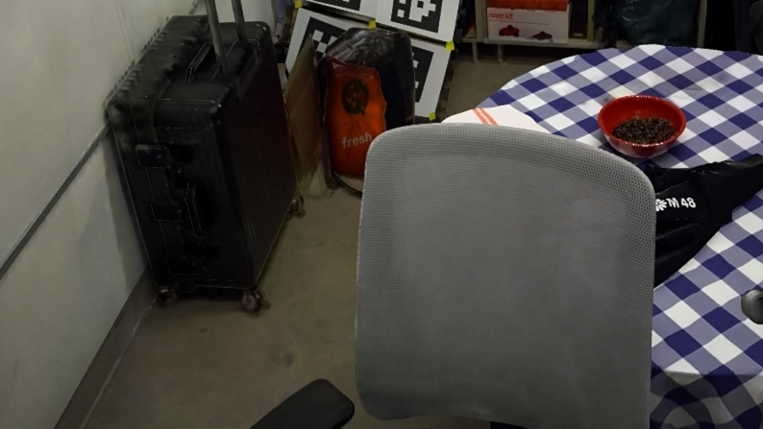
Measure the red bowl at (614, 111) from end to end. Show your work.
Physical span ≈ 16.0 cm
Edges: (599, 126), (685, 126)
Span in the image = 685 − 599 = 86 px
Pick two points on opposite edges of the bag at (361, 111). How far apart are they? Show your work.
Physical span ≈ 27.1 cm
Edges: (322, 114), (414, 109)
Span in the image = √((414 − 322)² + (114 − 109)²) = 92 px
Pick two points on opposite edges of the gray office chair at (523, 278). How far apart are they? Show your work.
Physical span ≈ 44.6 cm
Edges: (356, 273), (653, 283)
Span in the image = √((653 − 356)² + (283 − 273)²) = 297 px
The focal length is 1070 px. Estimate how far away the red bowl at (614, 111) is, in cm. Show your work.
Depth = focal length × physical span / span in the image = 1070 × 16.0 / 86 = 199.1 cm
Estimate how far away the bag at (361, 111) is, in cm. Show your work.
Depth = focal length × physical span / span in the image = 1070 × 27.1 / 92 = 315.2 cm
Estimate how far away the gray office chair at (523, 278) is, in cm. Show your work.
Depth = focal length × physical span / span in the image = 1070 × 44.6 / 297 = 160.7 cm
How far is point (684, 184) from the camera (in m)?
1.93
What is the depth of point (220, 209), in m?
2.59
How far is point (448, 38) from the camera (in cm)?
330.6
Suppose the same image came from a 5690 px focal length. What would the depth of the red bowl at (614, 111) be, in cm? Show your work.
Depth = focal length × physical span / span in the image = 5690 × 16.0 / 86 = 1058.6 cm
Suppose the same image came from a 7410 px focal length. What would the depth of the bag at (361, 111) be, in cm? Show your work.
Depth = focal length × physical span / span in the image = 7410 × 27.1 / 92 = 2182.7 cm
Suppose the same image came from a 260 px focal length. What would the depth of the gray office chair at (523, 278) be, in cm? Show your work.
Depth = focal length × physical span / span in the image = 260 × 44.6 / 297 = 39.0 cm
